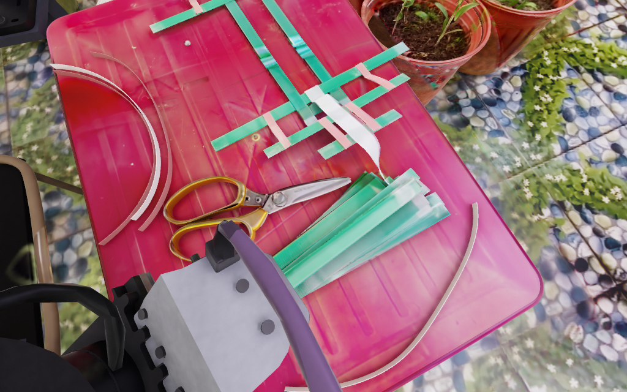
hey which is further back, the white strip at (473, 234) or the spot at pixel (397, 1) The spot at pixel (397, 1)
What's the depth of the brown handled scissors at (278, 196) in this frame? 11.6 inches
Let me know the depth of the green strip at (336, 218). 11.2 inches
how far away is the spot at pixel (112, 253) from the camera in this shot 11.5 inches
